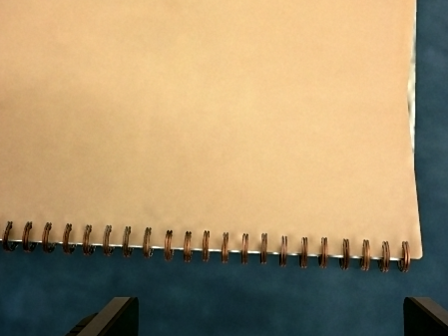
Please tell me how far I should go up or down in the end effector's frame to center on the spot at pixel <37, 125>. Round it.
Up 0.07m
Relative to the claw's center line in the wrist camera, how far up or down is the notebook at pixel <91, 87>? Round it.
Up 0.09m
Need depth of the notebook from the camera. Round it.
0.19m
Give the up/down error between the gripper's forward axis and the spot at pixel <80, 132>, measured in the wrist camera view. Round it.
Up 0.07m
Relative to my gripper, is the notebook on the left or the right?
Left
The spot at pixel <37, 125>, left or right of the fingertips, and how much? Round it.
Left 0.10m
